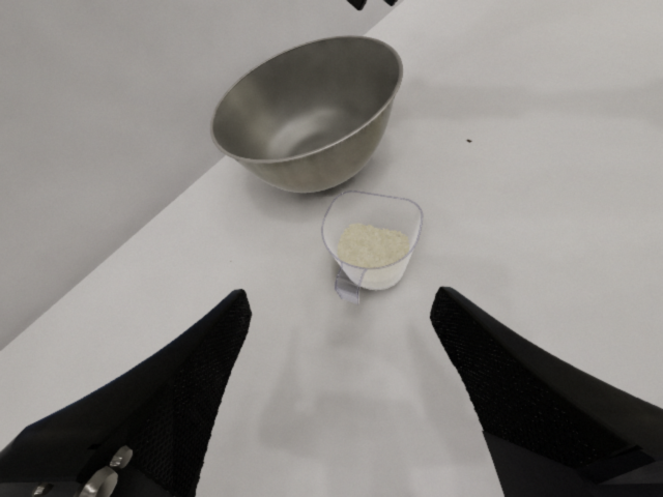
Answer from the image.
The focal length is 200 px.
The clear container seen at (380, 217) lies ahead of the gripper tips, along the gripper axis, by 84 millimeters.
From the hand's current position, the clear container seen at (380, 217) is to the right.
Lining up the fingers on the silver metal container seen at (286, 129) means moving them 78 millimeters left and 83 millimeters up.
To aim the arm at point (167, 165), jog it 260 millimeters left and 36 millimeters up.
